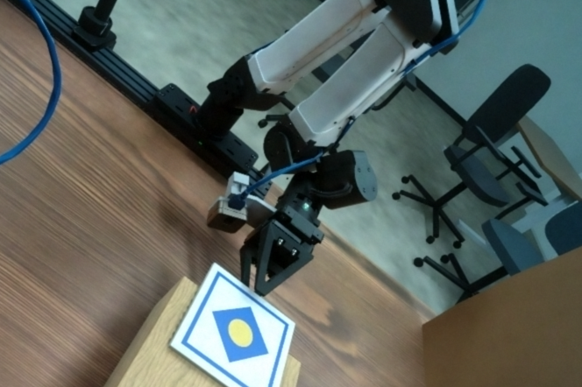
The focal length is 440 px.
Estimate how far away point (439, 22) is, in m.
0.46
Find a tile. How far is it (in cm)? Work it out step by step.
Location: (231, 312)
Edge pixels: (190, 304), (282, 370)
Apparent span = sqrt((282 - 190)**2 + (370 - 304)**2) = 113 px
Real span ~ 11.9 cm
Depth = focal length * real span / apparent span = 440 * 11.9 / 113 = 46.3 cm
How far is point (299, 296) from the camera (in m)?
0.67
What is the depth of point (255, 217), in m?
0.56
